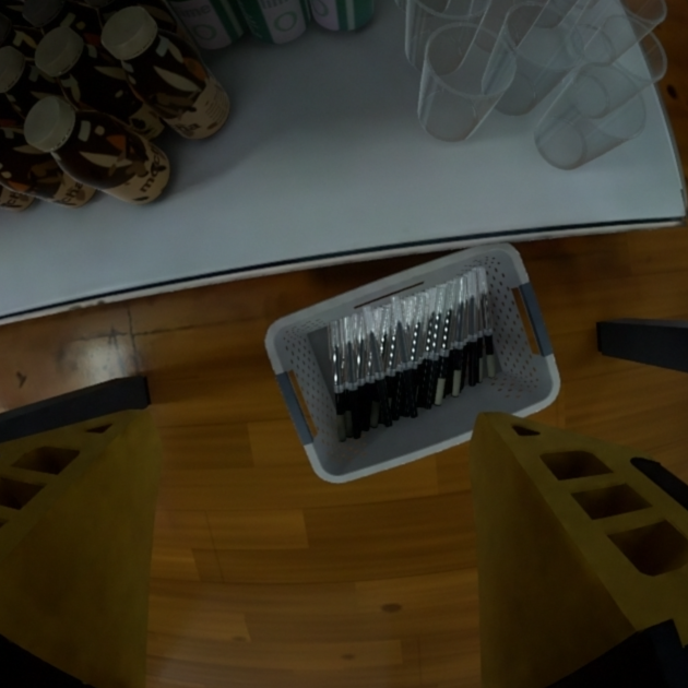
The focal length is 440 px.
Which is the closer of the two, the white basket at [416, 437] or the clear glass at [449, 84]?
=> The clear glass.
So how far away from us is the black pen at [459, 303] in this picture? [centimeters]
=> ~45.4 cm.
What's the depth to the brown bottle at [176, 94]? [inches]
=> ~10.3 in.
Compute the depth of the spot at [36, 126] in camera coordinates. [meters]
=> ~0.206 m.
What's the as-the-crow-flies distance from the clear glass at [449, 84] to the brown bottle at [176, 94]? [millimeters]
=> ~229 mm.
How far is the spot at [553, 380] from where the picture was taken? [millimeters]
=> ~378 mm.
